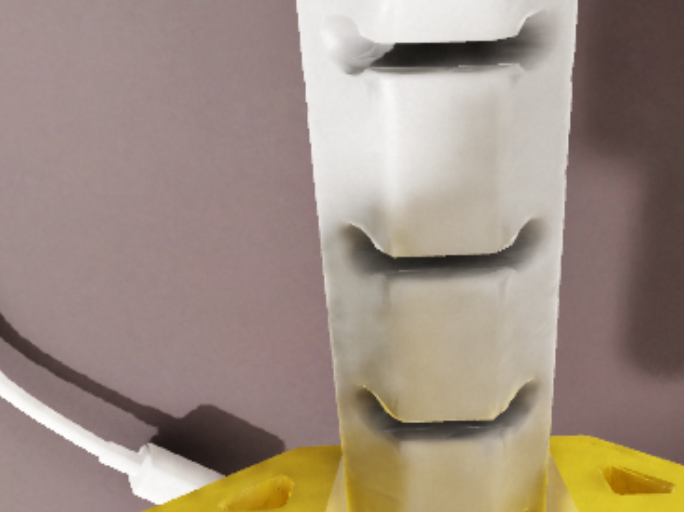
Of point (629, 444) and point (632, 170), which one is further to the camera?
point (629, 444)

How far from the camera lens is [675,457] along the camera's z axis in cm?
18.0

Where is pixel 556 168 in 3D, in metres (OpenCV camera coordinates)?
(0.015, -0.006, 0.065)

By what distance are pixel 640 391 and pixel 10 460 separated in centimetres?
12.0

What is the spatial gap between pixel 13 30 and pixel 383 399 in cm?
9.5

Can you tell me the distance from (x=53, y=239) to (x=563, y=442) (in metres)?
0.102

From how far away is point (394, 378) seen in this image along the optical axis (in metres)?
0.070

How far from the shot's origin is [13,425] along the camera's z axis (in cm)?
18.2

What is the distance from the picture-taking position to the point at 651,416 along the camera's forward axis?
0.175m

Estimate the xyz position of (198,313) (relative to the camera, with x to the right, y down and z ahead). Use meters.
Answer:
(-0.025, 0.010, 0.166)

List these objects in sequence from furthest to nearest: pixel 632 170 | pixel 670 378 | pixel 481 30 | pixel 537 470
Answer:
pixel 670 378
pixel 632 170
pixel 537 470
pixel 481 30

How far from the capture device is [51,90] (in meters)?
0.145

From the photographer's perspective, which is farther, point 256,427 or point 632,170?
point 256,427

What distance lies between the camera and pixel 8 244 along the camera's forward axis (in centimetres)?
16.0

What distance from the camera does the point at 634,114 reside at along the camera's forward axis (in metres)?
0.142

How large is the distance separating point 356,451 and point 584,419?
4.22 inches

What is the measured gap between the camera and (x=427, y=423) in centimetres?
7.5
